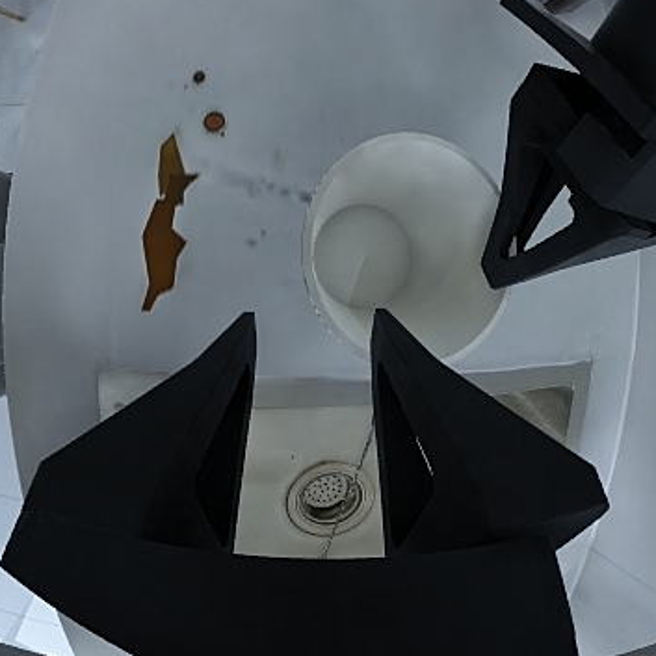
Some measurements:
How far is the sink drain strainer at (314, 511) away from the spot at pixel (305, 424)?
That's roughly 14 cm.

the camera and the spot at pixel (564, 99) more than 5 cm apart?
Yes

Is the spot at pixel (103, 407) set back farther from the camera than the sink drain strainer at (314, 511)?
No

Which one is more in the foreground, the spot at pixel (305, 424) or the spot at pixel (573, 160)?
The spot at pixel (573, 160) sits closer.

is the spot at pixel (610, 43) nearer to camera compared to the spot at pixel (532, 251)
Yes

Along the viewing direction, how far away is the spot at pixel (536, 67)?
Looks like 11 cm.

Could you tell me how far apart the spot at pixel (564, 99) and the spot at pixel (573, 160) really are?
I'd say 3 cm.

